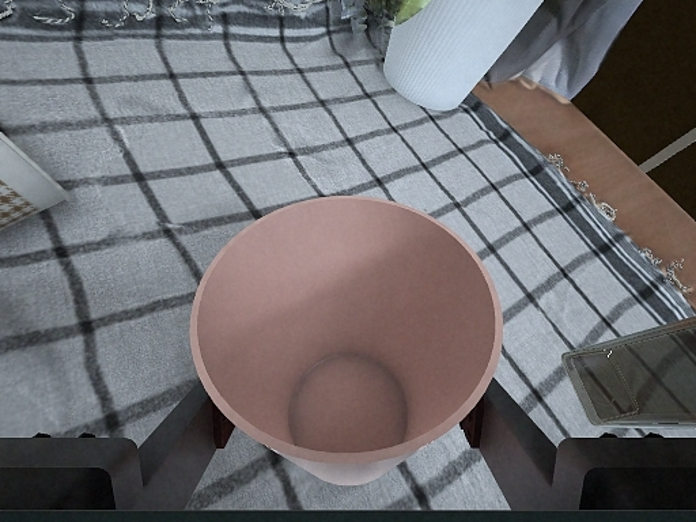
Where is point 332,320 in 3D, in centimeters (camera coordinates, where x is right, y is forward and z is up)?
(-0.8, 14.8, -2.9)

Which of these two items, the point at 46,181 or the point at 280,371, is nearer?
the point at 280,371

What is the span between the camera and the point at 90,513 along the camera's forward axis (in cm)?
3.7

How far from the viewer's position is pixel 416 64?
332 mm

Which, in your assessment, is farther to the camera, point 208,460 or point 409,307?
point 409,307

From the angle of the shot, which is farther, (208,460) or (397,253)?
(397,253)

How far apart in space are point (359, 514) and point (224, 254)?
0.067 meters

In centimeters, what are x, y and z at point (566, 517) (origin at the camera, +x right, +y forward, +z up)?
(2.6, 3.7, -3.0)

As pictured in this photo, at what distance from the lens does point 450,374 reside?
0.095 meters

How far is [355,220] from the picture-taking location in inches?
4.15

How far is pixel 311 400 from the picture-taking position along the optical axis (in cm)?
15.8

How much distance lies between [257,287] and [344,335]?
0.070 m

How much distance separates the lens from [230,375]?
0.268 ft

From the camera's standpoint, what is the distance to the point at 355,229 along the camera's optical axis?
0.108m

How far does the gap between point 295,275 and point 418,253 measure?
46 millimetres

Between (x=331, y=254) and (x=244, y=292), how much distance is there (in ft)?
0.115

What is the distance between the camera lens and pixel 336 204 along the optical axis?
3.95 inches
